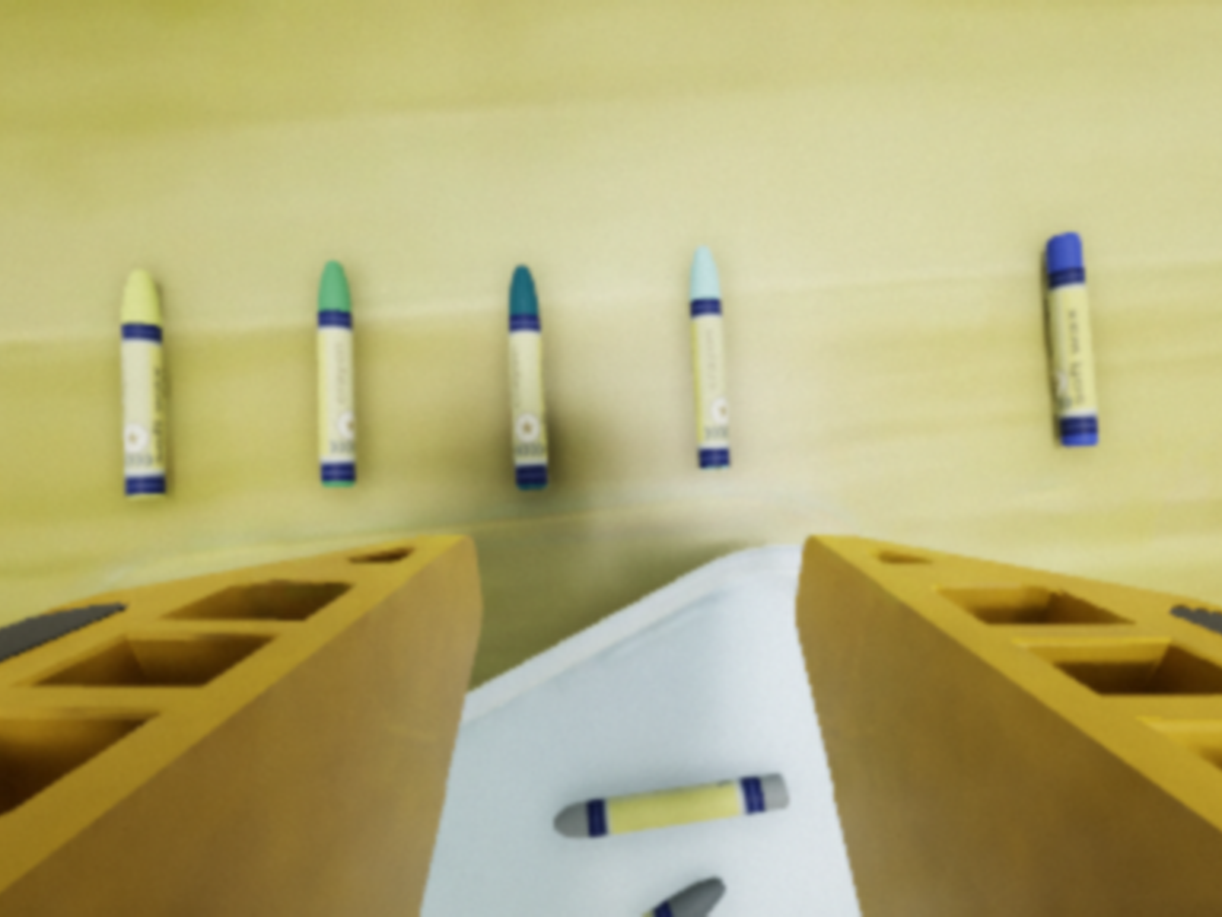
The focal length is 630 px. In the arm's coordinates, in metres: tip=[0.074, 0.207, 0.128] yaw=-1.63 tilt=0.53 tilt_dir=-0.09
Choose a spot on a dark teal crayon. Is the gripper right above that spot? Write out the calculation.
Dark teal crayon: at (526, 380)
Spot straight below the gripper: (623, 517)
Error right in the image ~ -0.031 m
Error up in the image ~ 0.043 m
Image right, in the arm's axes = (cos(yaw), sin(yaw)) = (cos(-1.63), sin(-1.63)) = (-0.059, -0.998)
Image up, in the arm's axes = (-sin(yaw), cos(yaw)) = (0.998, -0.059)
Move = error right * image right + error up * image up = -0.031 * (-0.059, -0.998) + 0.043 * (0.998, -0.059) = (0.045, 0.028) m
New position = tip + move = (0.074, 0.207) + (0.045, 0.028) = (0.119, 0.235) m
Distance to move = sqrt(0.045**2 + 0.028**2) = 0.053 m
Lined up (within 0.02 m)? 0.053 >= 0.02, so no
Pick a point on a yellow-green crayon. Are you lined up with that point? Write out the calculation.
Yellow-green crayon: at (135, 326)
Spot straight below the gripper: (623, 517)
Error right in the image ~ -0.153 m
Error up in the image ~ 0.059 m
Image right, in the arm's axes = (cos(yaw), sin(yaw)) = (cos(-1.63), sin(-1.63)) = (-0.059, -0.998)
Image up, in the arm's axes = (-sin(yaw), cos(yaw)) = (0.998, -0.059)
Move = error right * image right + error up * image up = -0.153 * (-0.059, -0.998) + 0.059 * (0.998, -0.059) = (0.068, 0.149) m
New position = tip + move = (0.074, 0.207) + (0.068, 0.149) = (0.142, 0.356) m
Distance to move = sqrt(0.068**2 + 0.149**2) = 0.164 m
Lined up (within 0.02 m)? 0.164 >= 0.02, so no
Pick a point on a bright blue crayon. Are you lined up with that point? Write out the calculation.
Bright blue crayon: at (1074, 300)
Spot straight below the gripper: (623, 517)
Error right in the image ~ 0.145 m
Error up in the image ~ 0.071 m
Image right, in the arm's axes = (cos(yaw), sin(yaw)) = (cos(-1.63), sin(-1.63)) = (-0.059, -0.998)
Image up, in the arm's axes = (-sin(yaw), cos(yaw)) = (0.998, -0.059)
Move = error right * image right + error up * image up = 0.145 * (-0.059, -0.998) + 0.071 * (0.998, -0.059) = (0.062, -0.149) m
New position = tip + move = (0.074, 0.207) + (0.062, -0.149) = (0.136, 0.058) m
Distance to move = sqrt(0.062**2 + (-0.149)**2) = 0.161 m
Lined up (within 0.02 m)? 0.161 >= 0.02, so no
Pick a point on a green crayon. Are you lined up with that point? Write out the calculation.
Green crayon: at (338, 326)
Spot straight below the gripper: (623, 517)
Error right in the image ~ -0.090 m
Error up in the image ~ 0.060 m
Image right, in the arm's axes = (cos(yaw), sin(yaw)) = (cos(-1.63), sin(-1.63)) = (-0.059, -0.998)
Image up, in the arm's axes = (-sin(yaw), cos(yaw)) = (0.998, -0.059)
Move = error right * image right + error up * image up = -0.090 * (-0.059, -0.998) + 0.060 * (0.998, -0.059) = (0.065, 0.086) m
New position = tip + move = (0.074, 0.207) + (0.065, 0.086) = (0.139, 0.293) m
Distance to move = sqrt(0.065**2 + 0.086**2) = 0.108 m
Lined up (within 0.02 m)? 0.108 >= 0.02, so no
